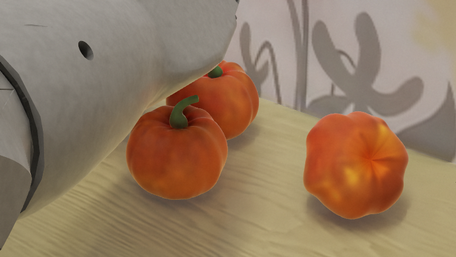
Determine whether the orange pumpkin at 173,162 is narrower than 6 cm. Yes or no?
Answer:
No.
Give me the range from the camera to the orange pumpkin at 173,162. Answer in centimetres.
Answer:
About 66.6 cm.
